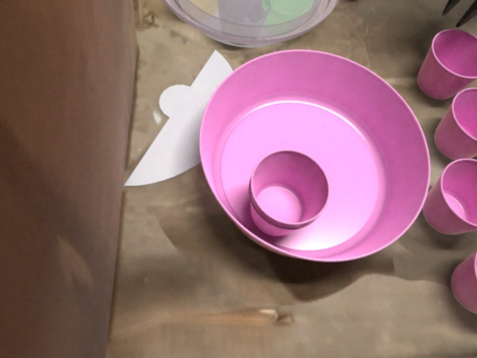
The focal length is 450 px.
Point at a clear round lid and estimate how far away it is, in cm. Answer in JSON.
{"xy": [230, 5], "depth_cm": 59.1}
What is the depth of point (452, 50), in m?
0.62
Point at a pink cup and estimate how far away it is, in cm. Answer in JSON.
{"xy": [472, 193], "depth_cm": 53.2}
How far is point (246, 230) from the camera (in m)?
0.43
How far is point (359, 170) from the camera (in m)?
0.56
